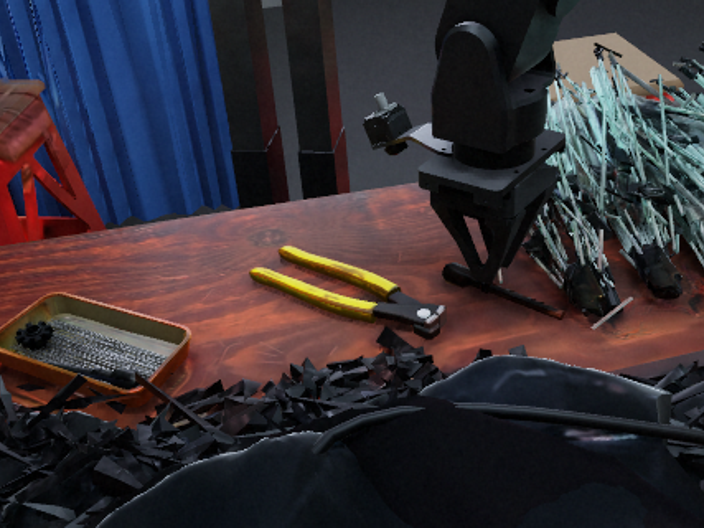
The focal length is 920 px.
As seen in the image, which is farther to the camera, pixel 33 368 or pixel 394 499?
pixel 33 368

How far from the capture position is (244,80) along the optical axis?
1.197 m

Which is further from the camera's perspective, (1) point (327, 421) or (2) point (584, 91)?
(2) point (584, 91)

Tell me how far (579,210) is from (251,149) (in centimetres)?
63.8

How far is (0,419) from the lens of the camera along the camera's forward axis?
59.5cm

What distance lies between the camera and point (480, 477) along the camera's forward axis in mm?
374

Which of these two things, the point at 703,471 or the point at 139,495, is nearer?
the point at 139,495

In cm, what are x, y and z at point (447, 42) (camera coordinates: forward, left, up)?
(57.4, -6.0, 13.9)

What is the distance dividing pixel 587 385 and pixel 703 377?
0.196 metres

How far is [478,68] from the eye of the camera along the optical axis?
1.868 feet

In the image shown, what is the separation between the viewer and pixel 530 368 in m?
0.434

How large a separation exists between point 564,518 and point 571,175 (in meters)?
0.454

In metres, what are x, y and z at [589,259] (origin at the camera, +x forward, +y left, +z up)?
(0.688, -0.179, 0.003)

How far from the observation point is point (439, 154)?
25.18 inches

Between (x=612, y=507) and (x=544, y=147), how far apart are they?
1.089 feet

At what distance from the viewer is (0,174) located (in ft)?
5.383

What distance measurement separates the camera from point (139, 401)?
0.624 metres
